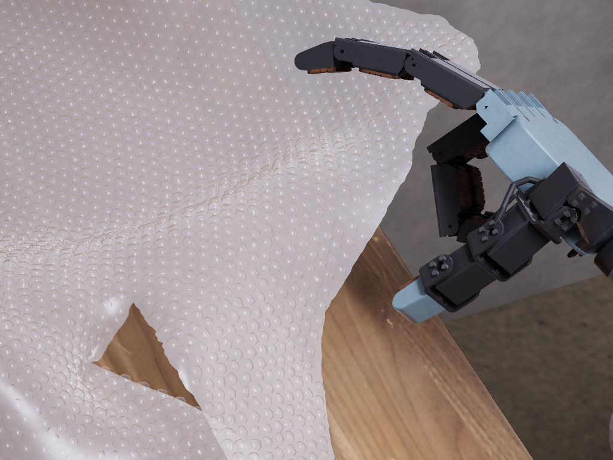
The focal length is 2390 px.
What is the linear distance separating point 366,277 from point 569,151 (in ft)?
0.758

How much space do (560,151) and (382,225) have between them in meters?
1.174

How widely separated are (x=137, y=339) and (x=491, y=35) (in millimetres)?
984

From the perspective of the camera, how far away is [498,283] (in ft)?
9.189

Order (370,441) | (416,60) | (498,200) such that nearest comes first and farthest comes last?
(416,60), (370,441), (498,200)

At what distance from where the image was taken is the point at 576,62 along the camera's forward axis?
8.452 ft

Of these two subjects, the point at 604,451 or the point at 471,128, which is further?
the point at 604,451

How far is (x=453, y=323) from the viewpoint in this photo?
2.804 m

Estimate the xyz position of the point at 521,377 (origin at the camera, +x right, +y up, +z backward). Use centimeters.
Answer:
(24.8, -17.1, -276.0)

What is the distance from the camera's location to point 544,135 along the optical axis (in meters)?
1.447

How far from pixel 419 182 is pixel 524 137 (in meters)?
1.170

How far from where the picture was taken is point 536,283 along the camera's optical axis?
2838 mm

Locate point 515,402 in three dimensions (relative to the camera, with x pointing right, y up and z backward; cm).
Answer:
(23.9, -19.8, -273.3)

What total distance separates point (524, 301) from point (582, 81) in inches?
13.65

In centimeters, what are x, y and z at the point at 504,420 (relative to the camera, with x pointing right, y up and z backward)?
(13.0, -12.5, -157.3)

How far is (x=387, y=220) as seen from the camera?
102.89 inches

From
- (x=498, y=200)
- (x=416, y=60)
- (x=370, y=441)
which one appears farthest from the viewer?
(x=498, y=200)

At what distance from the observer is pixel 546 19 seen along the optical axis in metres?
2.501

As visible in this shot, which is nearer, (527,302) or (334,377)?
(334,377)

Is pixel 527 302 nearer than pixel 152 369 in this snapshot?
No

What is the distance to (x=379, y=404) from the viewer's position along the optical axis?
1.569 metres

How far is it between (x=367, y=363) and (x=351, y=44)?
0.790ft

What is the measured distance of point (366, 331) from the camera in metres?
1.611
